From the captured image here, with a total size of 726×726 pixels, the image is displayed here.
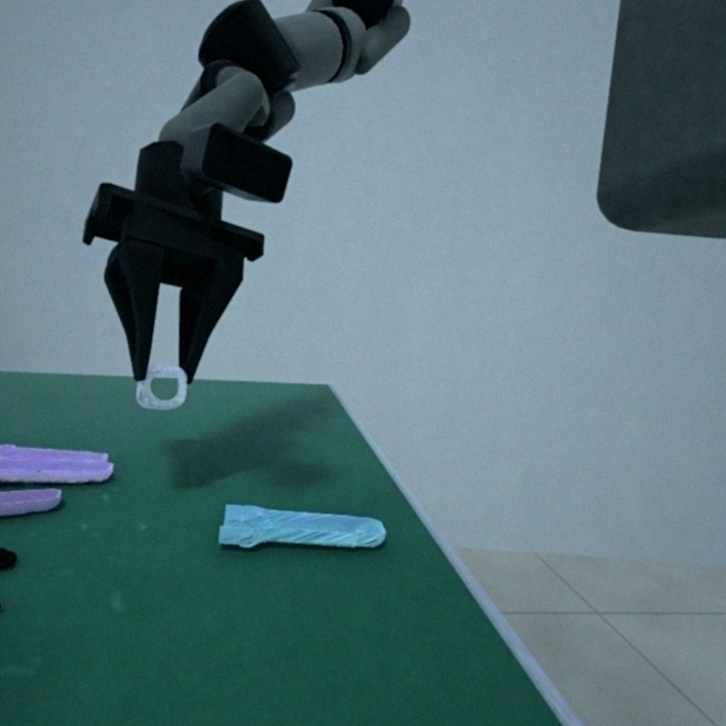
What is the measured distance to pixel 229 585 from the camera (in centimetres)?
18.3

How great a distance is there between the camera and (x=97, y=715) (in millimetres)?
118

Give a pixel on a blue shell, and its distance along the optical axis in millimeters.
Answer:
[322,529], 235 millimeters

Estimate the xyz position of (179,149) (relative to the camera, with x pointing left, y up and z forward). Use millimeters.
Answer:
(114, 132, 232)

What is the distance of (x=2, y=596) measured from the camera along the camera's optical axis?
15.5 centimetres

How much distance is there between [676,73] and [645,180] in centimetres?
4.1

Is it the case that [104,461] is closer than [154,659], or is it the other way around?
[154,659]

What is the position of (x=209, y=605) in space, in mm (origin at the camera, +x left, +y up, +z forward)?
(67, -102, 169)

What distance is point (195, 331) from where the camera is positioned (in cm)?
24.3

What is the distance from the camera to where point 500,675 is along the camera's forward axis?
160mm

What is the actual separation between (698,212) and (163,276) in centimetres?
28.4

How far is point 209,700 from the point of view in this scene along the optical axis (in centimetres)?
12.9

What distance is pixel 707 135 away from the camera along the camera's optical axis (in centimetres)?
17.3

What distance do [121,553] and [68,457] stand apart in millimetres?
141

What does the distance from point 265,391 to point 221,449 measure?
269mm

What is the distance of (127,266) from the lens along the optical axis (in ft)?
0.673

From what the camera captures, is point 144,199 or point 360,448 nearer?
point 144,199

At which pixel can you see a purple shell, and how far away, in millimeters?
(6,504), 205 millimeters
